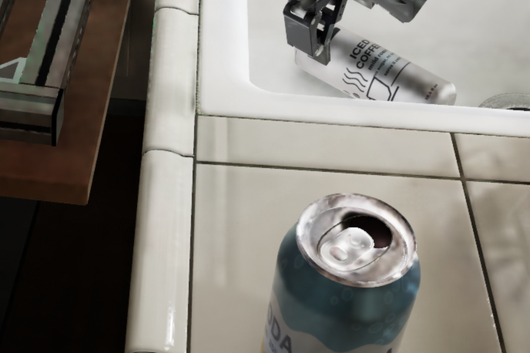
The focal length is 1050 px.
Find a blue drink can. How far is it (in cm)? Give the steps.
Location: (340, 332)
Opposite edges: (270, 293), (409, 319)
Span in pixels = sqrt((409 - 270)**2 + (319 - 293)**2) = 141 px
True span ~ 6.4 cm
Depth = focal length * true span / span in pixels = 1050 * 6.4 / 141 = 47.7 cm
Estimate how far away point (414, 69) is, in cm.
100.1
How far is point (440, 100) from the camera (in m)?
0.98
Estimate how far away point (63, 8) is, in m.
1.03
